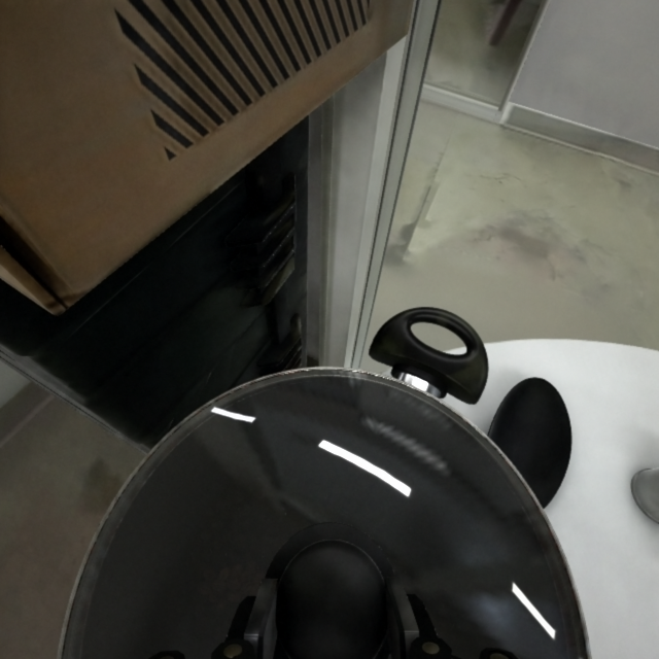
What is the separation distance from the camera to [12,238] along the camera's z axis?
0.130 meters

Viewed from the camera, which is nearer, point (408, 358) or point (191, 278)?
point (408, 358)

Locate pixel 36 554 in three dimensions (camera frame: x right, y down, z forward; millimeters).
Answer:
(-698, 536, 896)

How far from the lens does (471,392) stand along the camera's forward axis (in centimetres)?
25.2

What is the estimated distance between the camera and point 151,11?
130 mm

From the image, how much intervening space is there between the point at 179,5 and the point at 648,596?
0.455 metres

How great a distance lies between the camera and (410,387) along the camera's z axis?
0.791ft

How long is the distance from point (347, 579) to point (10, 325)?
0.737ft

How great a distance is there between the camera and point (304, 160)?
17.18 inches

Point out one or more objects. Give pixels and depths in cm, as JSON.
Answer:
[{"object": "black cooking pot", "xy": [453, 376], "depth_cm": 25.2}]

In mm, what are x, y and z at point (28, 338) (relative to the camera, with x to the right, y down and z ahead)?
(-183, 5, 228)

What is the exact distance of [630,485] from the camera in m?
0.321

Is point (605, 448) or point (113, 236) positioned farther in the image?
point (605, 448)

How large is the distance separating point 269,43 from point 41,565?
118.1cm

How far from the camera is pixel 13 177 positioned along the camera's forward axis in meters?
0.118

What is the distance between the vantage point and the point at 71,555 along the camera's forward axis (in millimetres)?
897

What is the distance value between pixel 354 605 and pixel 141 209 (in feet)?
0.603

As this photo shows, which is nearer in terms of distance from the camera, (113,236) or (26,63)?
(26,63)
